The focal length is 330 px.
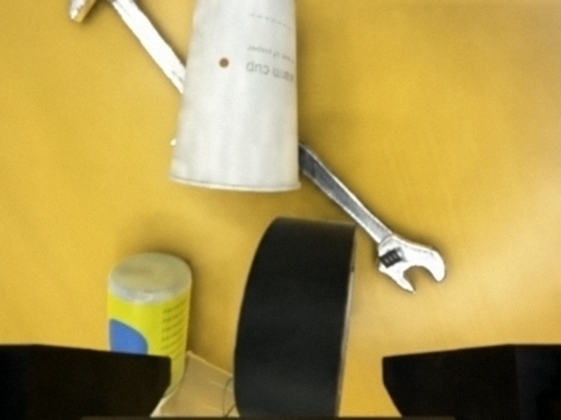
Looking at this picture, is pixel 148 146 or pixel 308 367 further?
pixel 148 146

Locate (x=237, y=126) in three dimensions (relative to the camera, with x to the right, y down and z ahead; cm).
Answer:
(-2.3, -4.4, 17.2)

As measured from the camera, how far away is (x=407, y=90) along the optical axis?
21.0 cm

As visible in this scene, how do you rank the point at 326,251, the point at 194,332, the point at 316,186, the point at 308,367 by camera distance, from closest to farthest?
the point at 308,367 < the point at 326,251 < the point at 316,186 < the point at 194,332

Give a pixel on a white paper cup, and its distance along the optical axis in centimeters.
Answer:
[247,143], 17.4 centimeters

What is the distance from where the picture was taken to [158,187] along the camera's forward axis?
0.28m

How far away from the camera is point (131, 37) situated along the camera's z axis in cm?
25.1

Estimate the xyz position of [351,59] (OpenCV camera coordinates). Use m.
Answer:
(0.047, -0.099, 0.214)

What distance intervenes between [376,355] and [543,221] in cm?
15.9

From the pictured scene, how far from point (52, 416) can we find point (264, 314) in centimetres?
9.0

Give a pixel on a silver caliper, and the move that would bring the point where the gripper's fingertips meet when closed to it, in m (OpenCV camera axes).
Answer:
(172, 66), offset (-0.079, -0.172, 0.109)

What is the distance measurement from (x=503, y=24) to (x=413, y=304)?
19.3 centimetres

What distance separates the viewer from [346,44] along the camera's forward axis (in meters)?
0.21

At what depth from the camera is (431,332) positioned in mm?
254

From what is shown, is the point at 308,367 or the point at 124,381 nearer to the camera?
the point at 124,381

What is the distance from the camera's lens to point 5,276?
0.38 meters

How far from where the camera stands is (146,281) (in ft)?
0.84

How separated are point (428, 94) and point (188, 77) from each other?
14.8 cm

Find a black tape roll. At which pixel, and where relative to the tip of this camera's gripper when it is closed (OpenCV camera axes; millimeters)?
[300,325], offset (10, -13, 13)

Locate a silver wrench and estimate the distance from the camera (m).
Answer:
[389,243], 0.231 m

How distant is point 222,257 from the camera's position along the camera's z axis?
288 mm
